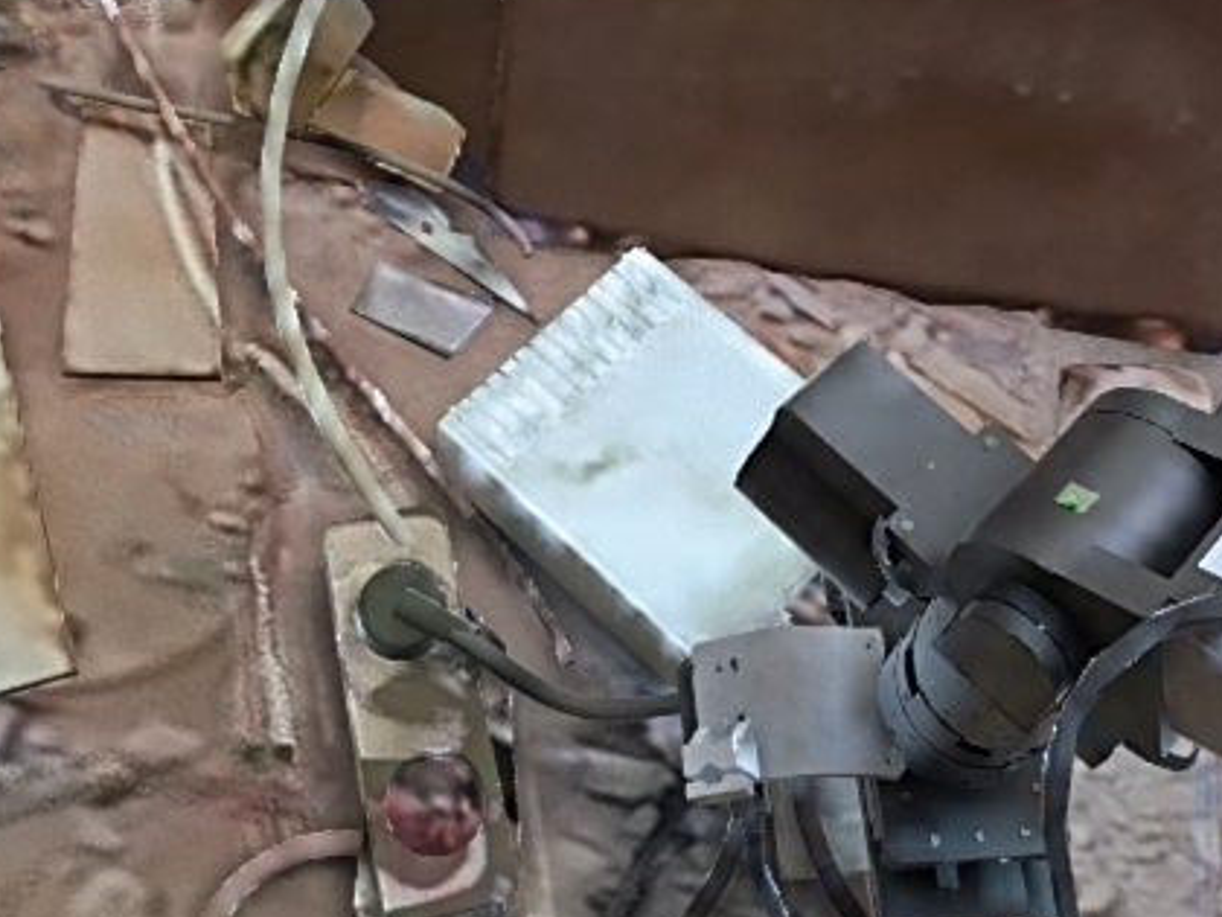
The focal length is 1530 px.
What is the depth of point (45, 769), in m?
0.609
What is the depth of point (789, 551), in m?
0.636
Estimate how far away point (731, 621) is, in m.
0.619
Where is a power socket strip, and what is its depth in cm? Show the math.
Position in the image: (405, 729)
Endpoints: (352, 729), (511, 717)
Span in the image = √((511 - 352)² + (729 - 717)²) = 159 px
Actual span ≈ 6.6 cm
Distance = focal length × actual span / span in the image = 1530 × 6.6 / 159 = 63.5 cm
